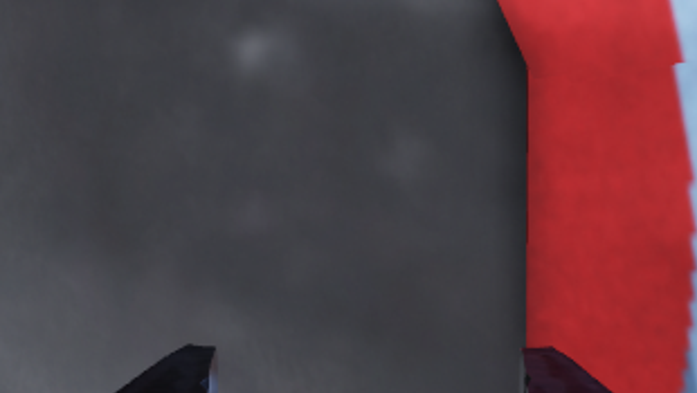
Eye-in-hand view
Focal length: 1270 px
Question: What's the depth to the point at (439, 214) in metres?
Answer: The point at (439, 214) sits about 0.211 m away.

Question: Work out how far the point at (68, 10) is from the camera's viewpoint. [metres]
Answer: Estimated at 0.249 m.

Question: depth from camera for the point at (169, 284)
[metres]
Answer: Approximately 0.252 m.

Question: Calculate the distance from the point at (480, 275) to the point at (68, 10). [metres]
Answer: Straight line: 0.099 m.

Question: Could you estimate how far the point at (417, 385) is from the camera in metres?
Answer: Estimated at 0.223 m.

